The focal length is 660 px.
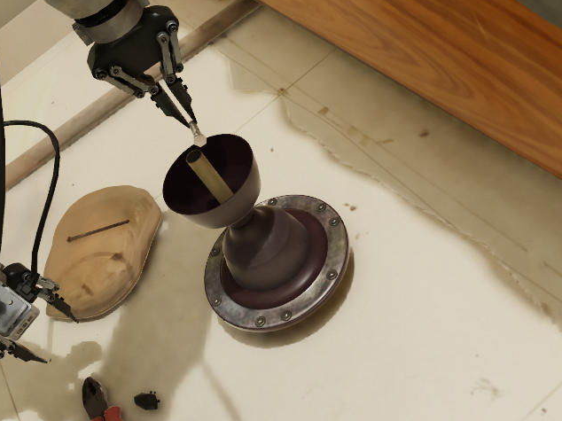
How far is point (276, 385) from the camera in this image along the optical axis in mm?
777

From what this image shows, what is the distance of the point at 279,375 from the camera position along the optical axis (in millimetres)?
783

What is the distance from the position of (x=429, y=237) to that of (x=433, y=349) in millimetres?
150

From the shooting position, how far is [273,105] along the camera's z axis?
108.4 centimetres

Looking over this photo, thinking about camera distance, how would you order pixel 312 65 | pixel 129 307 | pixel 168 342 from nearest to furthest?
1. pixel 168 342
2. pixel 129 307
3. pixel 312 65

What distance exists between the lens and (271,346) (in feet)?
2.664

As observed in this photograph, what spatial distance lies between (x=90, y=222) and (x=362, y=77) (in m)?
0.490

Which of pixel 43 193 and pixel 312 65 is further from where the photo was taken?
pixel 43 193

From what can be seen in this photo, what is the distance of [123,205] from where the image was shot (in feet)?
3.392

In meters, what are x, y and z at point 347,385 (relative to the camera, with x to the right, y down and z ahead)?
(0.075, 0.198, 0.740)

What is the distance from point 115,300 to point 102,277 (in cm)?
5.0

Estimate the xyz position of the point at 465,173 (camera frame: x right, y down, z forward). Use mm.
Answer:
(237, -48, 845)

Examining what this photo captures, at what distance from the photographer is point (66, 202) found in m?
1.160

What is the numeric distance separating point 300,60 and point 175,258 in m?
0.407

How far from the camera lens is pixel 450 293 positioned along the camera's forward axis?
0.755 m

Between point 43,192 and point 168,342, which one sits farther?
point 43,192

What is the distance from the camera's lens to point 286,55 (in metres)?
1.148
